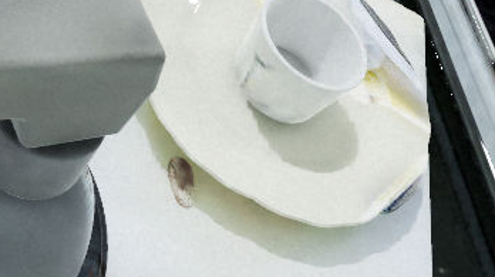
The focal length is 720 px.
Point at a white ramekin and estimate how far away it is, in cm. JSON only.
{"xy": [275, 54], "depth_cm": 44.1}
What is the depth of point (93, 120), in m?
0.186
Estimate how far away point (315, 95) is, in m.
0.454
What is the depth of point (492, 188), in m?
0.607
